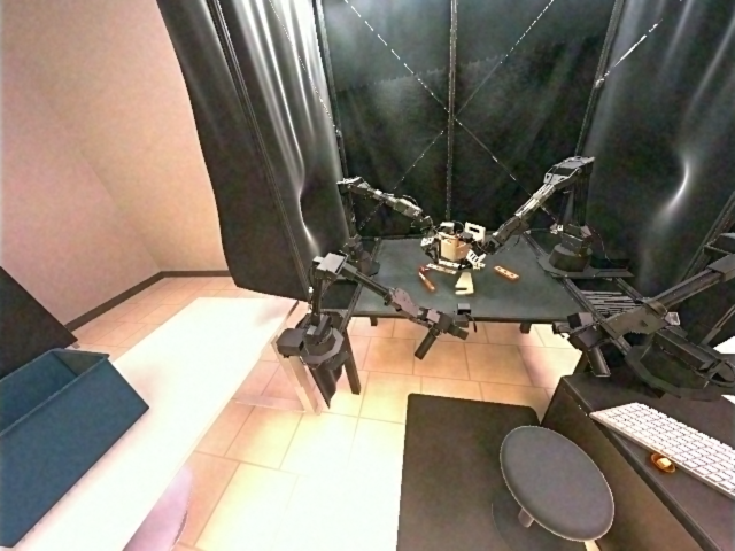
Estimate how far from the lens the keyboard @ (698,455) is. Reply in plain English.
It's roughly 0.641m from the lens.
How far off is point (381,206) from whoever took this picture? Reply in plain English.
1.514m.
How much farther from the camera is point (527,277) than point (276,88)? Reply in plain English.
About 0.201m.
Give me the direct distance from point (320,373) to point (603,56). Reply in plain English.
It comes to 1.852m.
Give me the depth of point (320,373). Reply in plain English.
Estimated at 1.216m.
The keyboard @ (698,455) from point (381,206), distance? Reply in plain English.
Somewhere around 1.501m.
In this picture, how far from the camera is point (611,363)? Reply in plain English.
About 1.038m.
